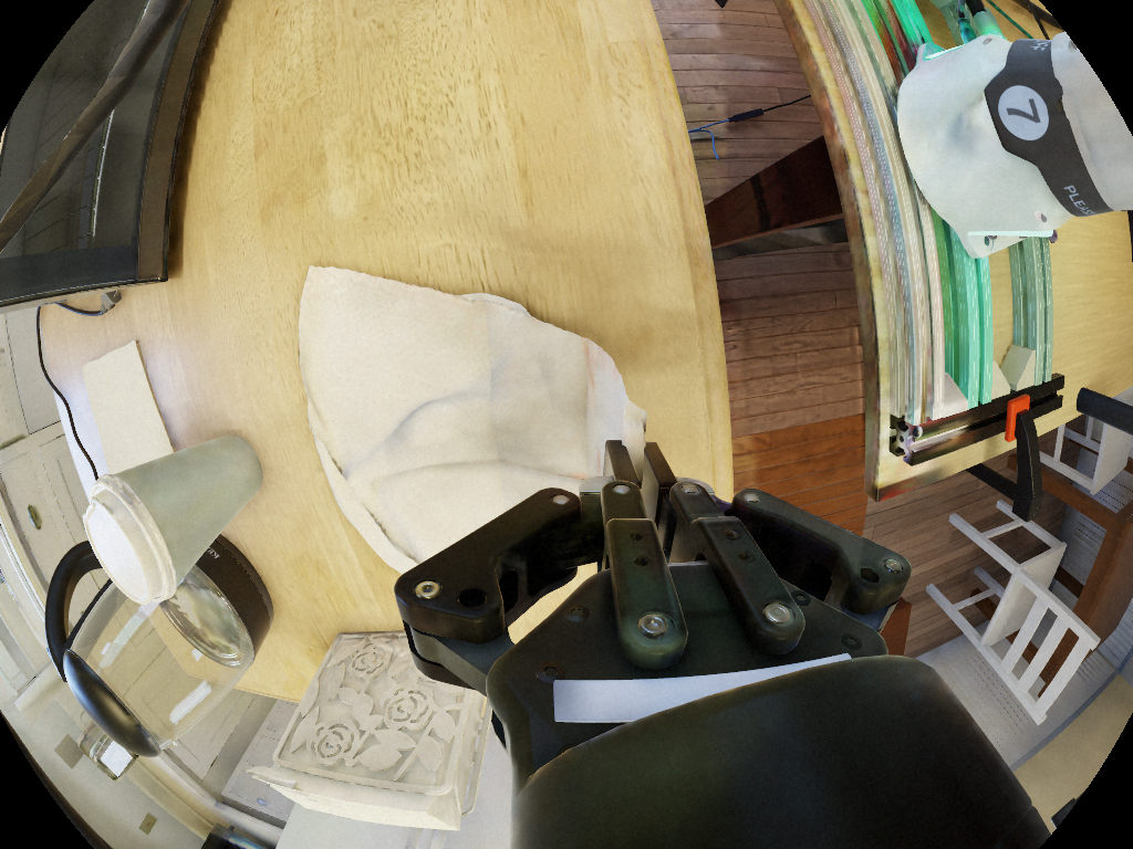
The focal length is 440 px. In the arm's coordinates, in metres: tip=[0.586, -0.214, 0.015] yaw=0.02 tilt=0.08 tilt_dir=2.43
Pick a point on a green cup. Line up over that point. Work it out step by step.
Green cup: at (196, 481)
Where the gripper would land: (612, 397)
Error right in the picture ~ -0.276 m
Error up in the picture ~ -0.045 m
Picture right, in the arm's axes = (cos(yaw), sin(yaw)) = (cos(0.02), sin(0.02)) = (1.000, 0.020)
Picture up, in the arm's axes = (-sin(yaw), cos(yaw)) = (-0.020, 1.000)
Move = error right * picture right + error up * picture up = -0.276 * (1.000, 0.020) + (-0.045) * (-0.020, 1.000) = (-0.275, -0.051) m
Target = tip + move = (0.586, -0.214) + (-0.275, -0.051) = (0.311, -0.265) m
Distance to move = sqrt((-0.275)**2 + (-0.051)**2) = 0.280 m
Lined up already (within 0.02 m)? 0.280 >= 0.02, so no
